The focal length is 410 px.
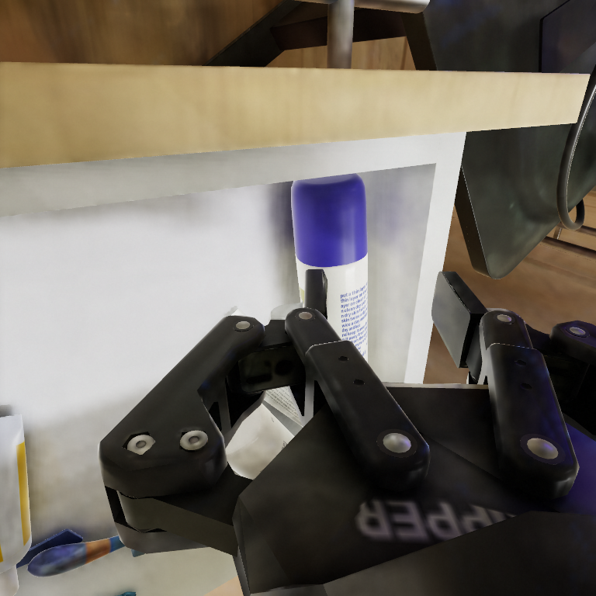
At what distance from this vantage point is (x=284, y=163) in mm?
140

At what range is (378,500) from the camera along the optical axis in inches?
2.79

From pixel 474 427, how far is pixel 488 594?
0.173ft

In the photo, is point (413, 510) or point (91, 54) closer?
point (413, 510)

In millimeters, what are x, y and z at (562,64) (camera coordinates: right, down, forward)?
(165, -146, 259)

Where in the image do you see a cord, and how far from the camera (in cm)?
(576, 128), 23.6 cm

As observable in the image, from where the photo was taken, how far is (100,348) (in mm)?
190

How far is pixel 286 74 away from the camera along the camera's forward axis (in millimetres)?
97

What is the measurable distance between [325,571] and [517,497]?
0.119ft

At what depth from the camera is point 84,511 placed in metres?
0.222

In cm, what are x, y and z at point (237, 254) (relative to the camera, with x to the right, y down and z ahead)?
(-3.0, -2.2, 20.7)

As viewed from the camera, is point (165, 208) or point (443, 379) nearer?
point (165, 208)

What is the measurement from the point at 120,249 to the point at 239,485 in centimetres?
12.9

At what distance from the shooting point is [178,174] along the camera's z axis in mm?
124

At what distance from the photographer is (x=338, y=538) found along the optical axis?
0.065m

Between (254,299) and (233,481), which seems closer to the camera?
(233,481)

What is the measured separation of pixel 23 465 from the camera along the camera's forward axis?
0.183m

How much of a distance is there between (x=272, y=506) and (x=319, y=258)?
13.6 centimetres
